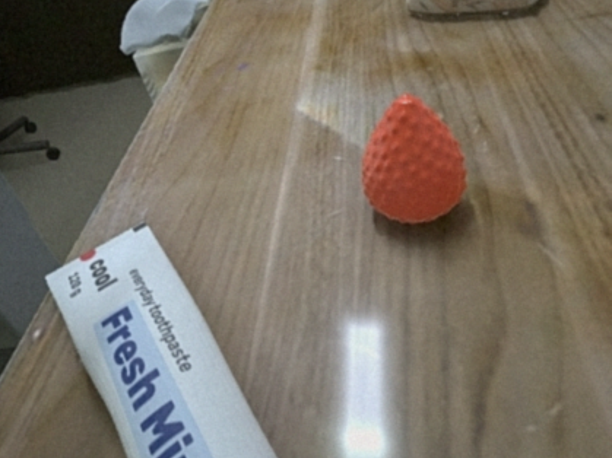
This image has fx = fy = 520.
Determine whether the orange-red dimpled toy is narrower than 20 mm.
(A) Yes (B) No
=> B
